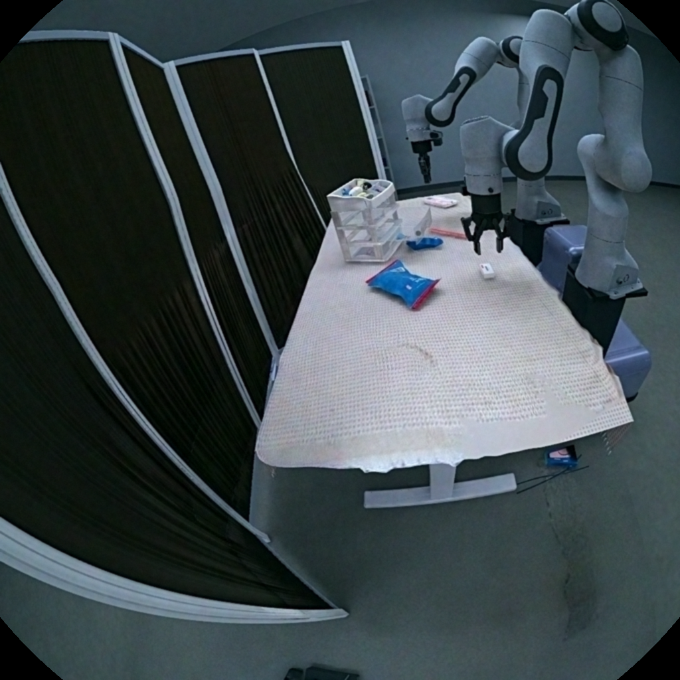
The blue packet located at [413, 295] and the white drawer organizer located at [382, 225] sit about thirty-seven centimetres from each other.
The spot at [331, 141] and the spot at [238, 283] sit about ninety-eight centimetres from each other.
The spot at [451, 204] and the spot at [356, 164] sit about seventy-three centimetres from each other.
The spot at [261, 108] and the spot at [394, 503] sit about one hundred eighty-four centimetres from each other.
